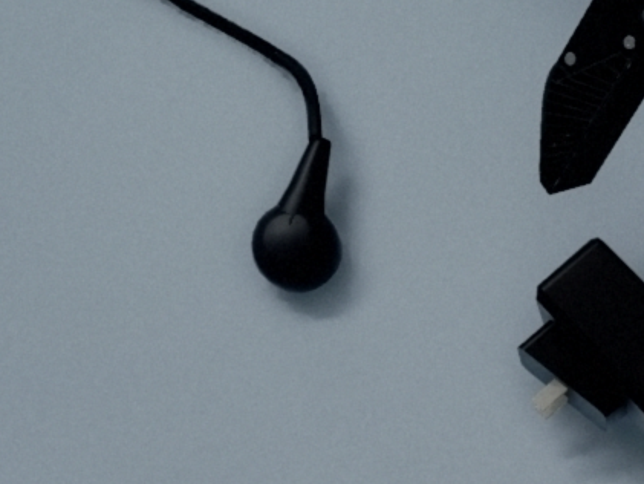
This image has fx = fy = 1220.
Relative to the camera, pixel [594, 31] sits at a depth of 39.3 cm.
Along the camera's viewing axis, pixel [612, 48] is 38.9 cm out.
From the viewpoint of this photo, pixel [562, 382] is 42.3 cm away.
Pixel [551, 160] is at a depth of 42.1 cm.
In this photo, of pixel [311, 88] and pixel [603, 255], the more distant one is pixel [311, 88].
